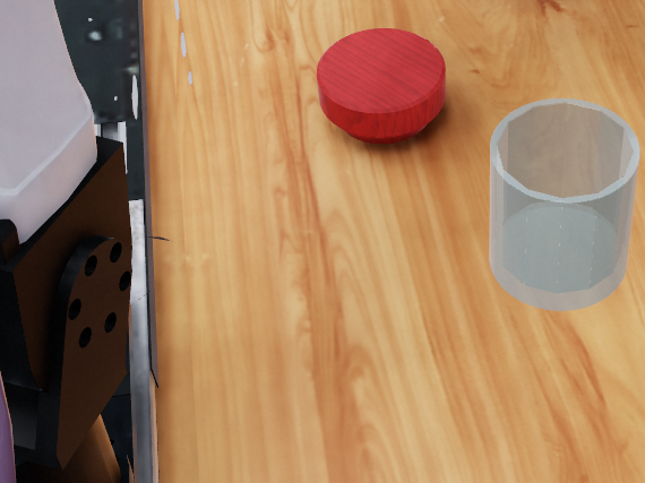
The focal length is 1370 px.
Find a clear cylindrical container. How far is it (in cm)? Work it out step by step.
Location: (552, 183)
Edges: (563, 310), (565, 98)
Size in the image = √((565 − 563)² + (310 − 98)²) = 212 px
Physical size ≈ 8.8 cm
Distance = focal length × physical size ÷ size in the image = 1370 × 8.8 ÷ 212 = 56.9 cm
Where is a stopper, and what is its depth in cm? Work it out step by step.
Location: (380, 86)
Edges: (318, 85), (445, 85)
Size in the image = 445 − 318 = 127 px
Physical size ≈ 5.8 cm
Distance = focal length × physical size ÷ size in the image = 1370 × 5.8 ÷ 127 = 62.6 cm
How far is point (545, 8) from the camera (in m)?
0.713
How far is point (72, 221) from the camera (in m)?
0.397
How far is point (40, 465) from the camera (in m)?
0.427
